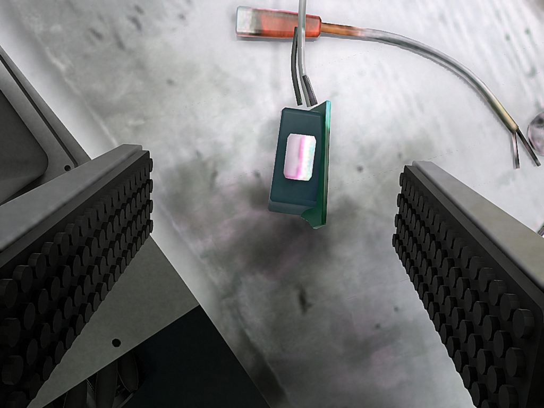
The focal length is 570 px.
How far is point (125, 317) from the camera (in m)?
0.61
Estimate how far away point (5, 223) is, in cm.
7.3
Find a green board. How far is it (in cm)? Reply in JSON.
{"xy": [308, 173], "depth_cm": 14.8}
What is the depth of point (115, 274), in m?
0.10
